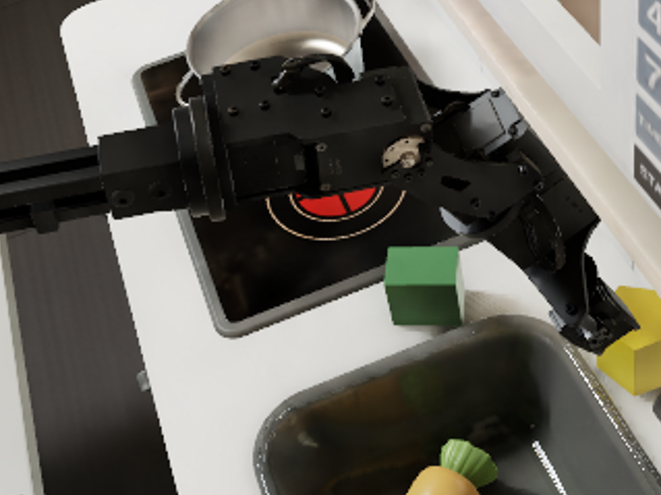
Input: Is the green block at column 411, row 270 small enough across to fit a 0.7 inches opening?
a: Yes b: No
Output: b
